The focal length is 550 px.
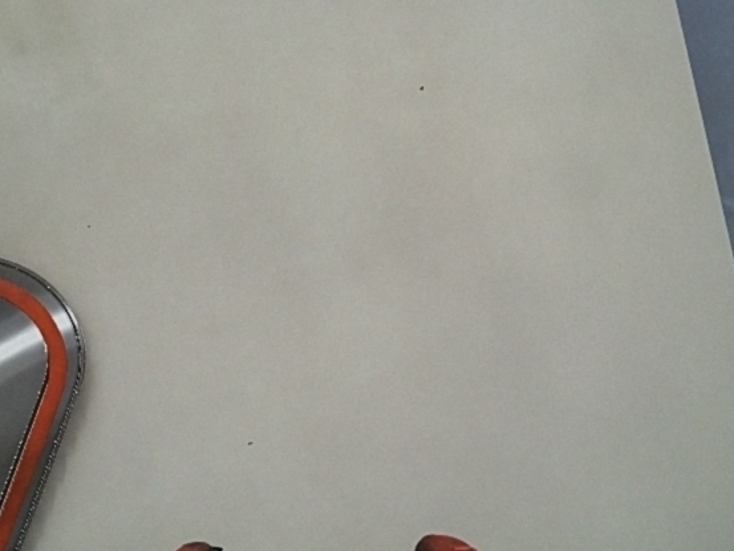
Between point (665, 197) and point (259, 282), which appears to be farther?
point (665, 197)

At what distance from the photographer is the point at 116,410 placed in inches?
8.76

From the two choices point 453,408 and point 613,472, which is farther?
point 613,472

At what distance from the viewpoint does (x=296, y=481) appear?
0.860ft

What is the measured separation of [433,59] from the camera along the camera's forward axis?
26.9 cm

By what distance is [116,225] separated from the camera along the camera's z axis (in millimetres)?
213

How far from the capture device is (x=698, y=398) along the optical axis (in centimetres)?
37.7

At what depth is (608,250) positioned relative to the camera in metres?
0.332

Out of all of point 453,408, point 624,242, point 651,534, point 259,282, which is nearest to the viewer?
point 259,282

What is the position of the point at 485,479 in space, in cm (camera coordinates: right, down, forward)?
(6.0, 10.6, 31.0)

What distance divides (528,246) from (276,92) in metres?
0.158

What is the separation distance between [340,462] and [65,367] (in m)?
0.134

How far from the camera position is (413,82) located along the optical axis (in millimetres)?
265

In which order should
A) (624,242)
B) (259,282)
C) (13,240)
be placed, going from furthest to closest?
(624,242), (259,282), (13,240)

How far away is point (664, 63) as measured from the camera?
33.6 centimetres

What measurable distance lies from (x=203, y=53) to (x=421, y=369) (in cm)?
18.2

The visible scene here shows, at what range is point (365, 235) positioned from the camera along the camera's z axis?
263mm

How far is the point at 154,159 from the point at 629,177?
10.44 inches

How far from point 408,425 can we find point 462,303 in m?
0.067

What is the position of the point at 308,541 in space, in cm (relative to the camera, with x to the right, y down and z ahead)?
(-2.9, 12.3, 26.8)

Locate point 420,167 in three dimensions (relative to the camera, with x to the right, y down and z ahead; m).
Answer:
(0.025, -0.053, 0.272)

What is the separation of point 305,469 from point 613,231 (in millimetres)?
216
